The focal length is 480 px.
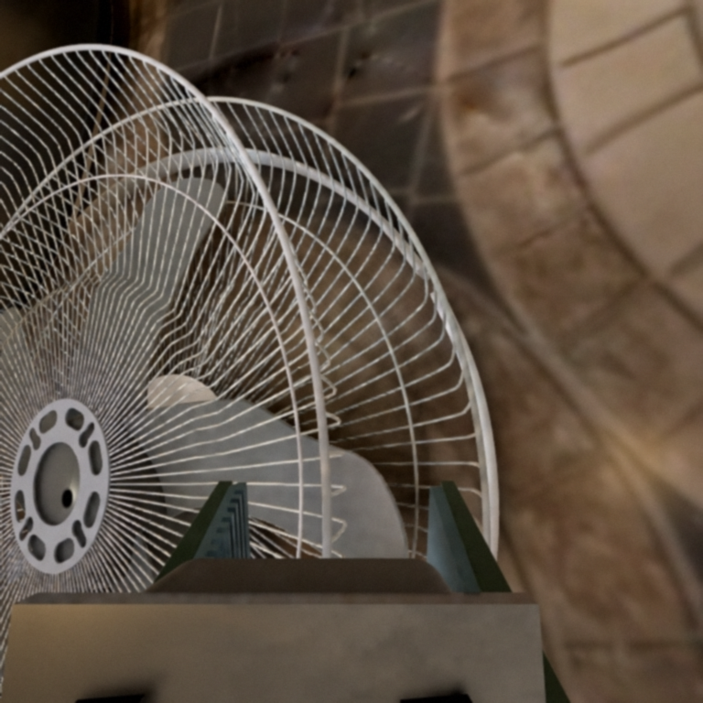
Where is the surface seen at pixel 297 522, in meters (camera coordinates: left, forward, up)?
(0.024, 0.209, -0.075)

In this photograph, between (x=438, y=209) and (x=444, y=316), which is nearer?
(x=444, y=316)

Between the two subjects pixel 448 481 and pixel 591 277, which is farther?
pixel 591 277

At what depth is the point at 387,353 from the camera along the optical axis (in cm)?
23.1

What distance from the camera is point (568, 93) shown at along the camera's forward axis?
8.65 inches

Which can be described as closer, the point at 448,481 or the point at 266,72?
the point at 448,481

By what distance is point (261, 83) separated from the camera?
0.323 m

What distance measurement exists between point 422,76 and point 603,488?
0.224 meters

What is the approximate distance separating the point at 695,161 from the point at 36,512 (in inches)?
14.14

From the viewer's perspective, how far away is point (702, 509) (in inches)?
6.79

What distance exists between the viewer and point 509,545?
0.202 m

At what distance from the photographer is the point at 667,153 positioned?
196mm

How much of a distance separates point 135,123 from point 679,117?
1.235ft

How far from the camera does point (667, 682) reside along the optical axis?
17.0 cm

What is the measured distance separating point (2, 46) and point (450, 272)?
494 mm

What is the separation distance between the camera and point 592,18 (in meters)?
0.220

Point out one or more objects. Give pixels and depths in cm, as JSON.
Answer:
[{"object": "white wire fan cage", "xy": [27, 486], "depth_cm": 27.3}]

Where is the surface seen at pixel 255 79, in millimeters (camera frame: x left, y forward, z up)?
(65, 327, 185)
